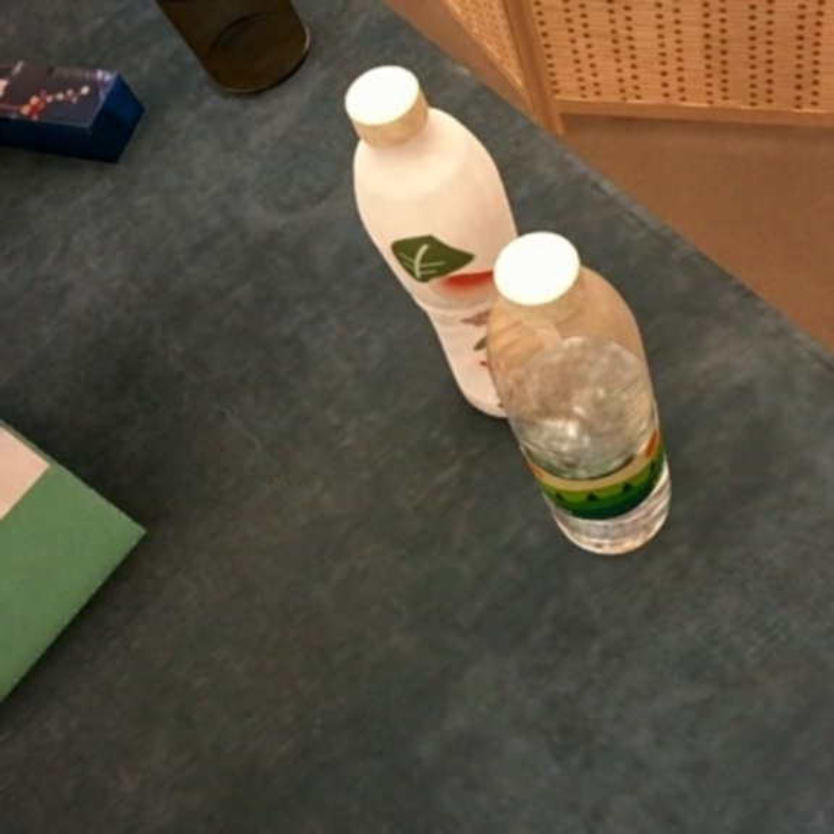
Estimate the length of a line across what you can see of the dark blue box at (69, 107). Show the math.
True span ~ 6.3 cm
Edge pixels: (64, 156), (74, 68)
Span in the image = sqrt((74 - 64)**2 + (156 - 68)**2) = 89 px
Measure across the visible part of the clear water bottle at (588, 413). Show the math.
True span ~ 6.0 cm
Edge pixels: (518, 438), (652, 391)
Span in the image = sqrt((652 - 518)**2 + (438 - 391)**2) = 142 px
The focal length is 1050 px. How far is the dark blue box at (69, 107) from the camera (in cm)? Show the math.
Depth = focal length * true span / span in the image = 1050 * 6.3 / 89 = 74.3 cm
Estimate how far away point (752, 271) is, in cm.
149.8
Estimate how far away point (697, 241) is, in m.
1.538
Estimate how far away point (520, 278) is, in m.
0.369
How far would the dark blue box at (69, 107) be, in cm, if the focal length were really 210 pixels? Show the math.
Depth = focal length * true span / span in the image = 210 * 6.3 / 89 = 14.9 cm
